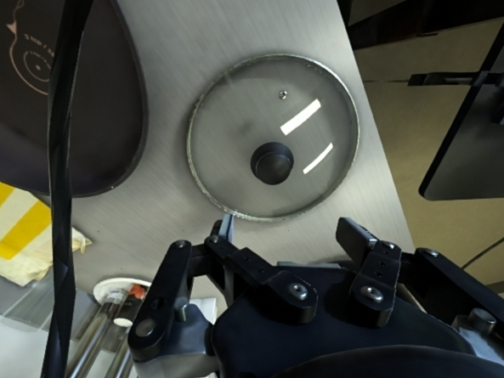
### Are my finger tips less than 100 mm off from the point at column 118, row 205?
No.

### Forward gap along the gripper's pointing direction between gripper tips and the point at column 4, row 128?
126 mm.

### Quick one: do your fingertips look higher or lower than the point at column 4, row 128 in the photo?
Lower.

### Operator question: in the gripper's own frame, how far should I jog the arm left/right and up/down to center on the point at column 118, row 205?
Left 275 mm and down 55 mm.

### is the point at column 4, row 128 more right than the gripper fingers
No.

